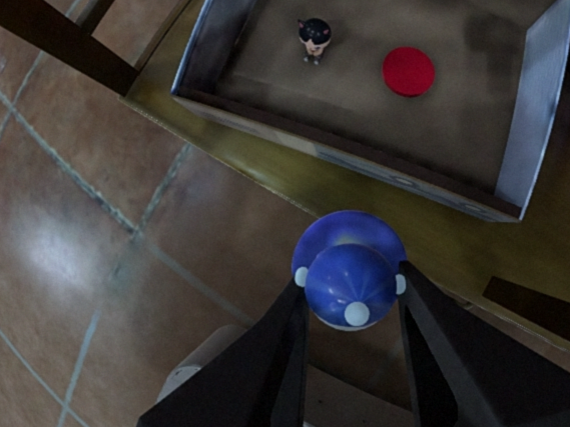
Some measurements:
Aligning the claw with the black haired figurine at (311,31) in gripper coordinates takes 0.9 inches left and 2.7 inches up.
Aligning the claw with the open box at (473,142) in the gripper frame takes 4.5 inches right and 0.6 inches down.
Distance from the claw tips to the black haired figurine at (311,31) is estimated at 7.8 inches.
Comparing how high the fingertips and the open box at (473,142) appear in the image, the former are lower.
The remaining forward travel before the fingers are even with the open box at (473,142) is 6.8 inches.
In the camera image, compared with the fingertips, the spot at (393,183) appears higher.
